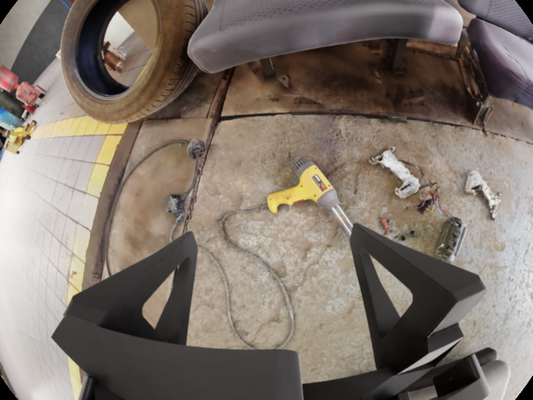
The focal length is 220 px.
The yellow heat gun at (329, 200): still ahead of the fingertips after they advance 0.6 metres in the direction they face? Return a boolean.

False

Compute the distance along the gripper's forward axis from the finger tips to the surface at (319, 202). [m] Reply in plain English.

That'd be 0.364 metres.

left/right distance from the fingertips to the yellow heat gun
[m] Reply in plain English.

Something like 0.156 metres right.

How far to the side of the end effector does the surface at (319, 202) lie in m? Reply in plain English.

0.135 metres right or so.

